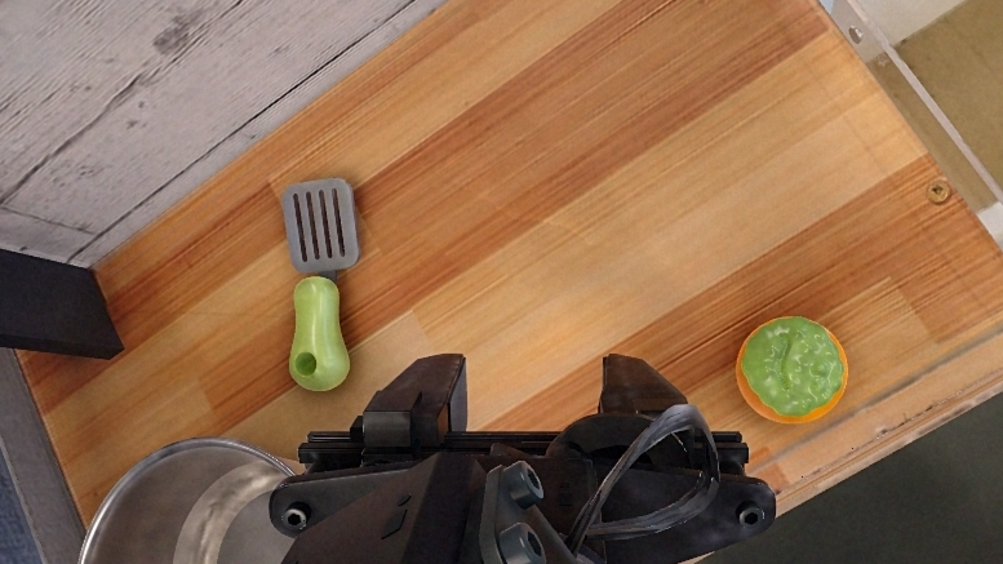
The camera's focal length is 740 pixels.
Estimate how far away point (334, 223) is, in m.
0.321
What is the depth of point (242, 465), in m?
0.298
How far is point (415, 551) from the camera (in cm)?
7.4
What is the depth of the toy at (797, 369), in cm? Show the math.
Real size: about 3.7 cm
Edges: (736, 369), (847, 369)
Apparent size = 847 - 736 = 111 px
Distance from the camera = focal length * real size / apparent size = 740 * 3.7 / 111 = 24.7 cm
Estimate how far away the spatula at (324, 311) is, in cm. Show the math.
Real size: about 9.1 cm
Edges: (318, 179), (328, 389)
Apparent size = sqrt((328 - 318)^2 + (389 - 179)^2) = 210 px
Distance from the camera = focal length * real size / apparent size = 740 * 9.1 / 210 = 32.1 cm
